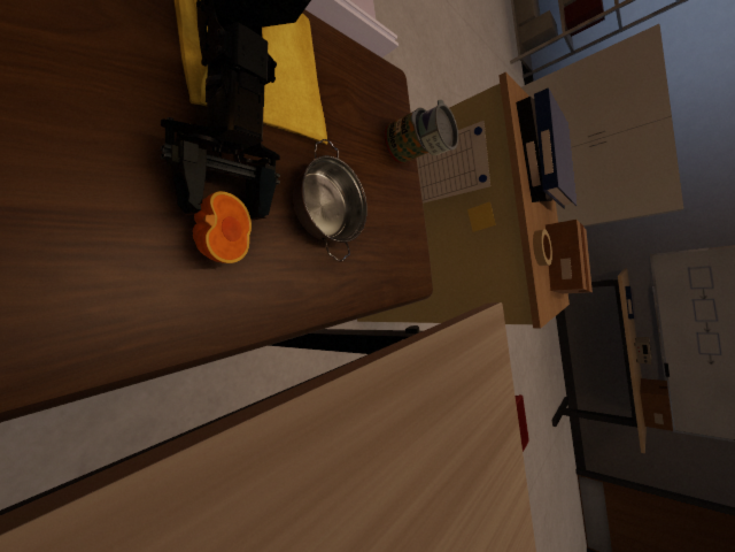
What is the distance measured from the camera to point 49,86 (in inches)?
8.74

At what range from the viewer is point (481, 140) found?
1.00 m

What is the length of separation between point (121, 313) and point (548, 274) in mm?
1123

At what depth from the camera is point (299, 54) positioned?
1.247 feet

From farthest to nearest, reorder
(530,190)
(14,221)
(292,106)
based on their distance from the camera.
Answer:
(530,190) → (292,106) → (14,221)

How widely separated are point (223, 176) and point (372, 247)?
0.21 m

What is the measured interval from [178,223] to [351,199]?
20.5 cm

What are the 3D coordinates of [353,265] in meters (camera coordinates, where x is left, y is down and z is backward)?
(0.019, -0.014, -0.423)

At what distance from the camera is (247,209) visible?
0.30 metres

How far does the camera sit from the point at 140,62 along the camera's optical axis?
0.26 metres

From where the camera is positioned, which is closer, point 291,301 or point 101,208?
point 101,208

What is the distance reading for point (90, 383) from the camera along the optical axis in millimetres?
223

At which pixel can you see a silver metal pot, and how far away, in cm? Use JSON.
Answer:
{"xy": [326, 177], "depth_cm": 40.2}

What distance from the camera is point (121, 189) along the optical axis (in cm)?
24.6

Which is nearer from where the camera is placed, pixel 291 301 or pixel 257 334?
pixel 257 334

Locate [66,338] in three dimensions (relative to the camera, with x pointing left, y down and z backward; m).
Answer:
(0.199, 0.041, -0.216)

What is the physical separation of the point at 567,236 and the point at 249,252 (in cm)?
105.0

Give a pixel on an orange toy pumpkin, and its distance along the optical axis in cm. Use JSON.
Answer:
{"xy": [213, 239], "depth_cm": 26.2}

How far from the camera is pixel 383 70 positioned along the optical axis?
51.5 centimetres
